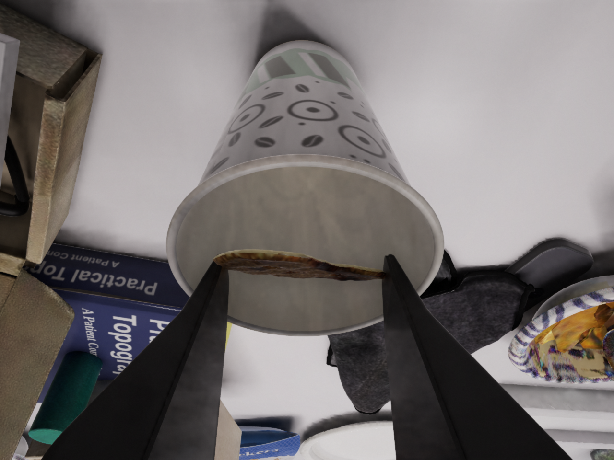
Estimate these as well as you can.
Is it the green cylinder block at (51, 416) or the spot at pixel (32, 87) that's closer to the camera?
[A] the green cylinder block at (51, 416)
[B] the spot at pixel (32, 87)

B

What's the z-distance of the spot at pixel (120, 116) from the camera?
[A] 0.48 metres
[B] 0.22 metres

B

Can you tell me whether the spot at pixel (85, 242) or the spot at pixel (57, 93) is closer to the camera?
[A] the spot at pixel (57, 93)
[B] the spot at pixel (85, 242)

A

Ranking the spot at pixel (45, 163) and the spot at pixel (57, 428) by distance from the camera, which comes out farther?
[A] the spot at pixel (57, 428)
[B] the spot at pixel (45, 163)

A

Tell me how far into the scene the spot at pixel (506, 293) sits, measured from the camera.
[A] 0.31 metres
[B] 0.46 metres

A

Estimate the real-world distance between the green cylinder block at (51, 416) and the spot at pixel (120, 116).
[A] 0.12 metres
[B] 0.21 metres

B

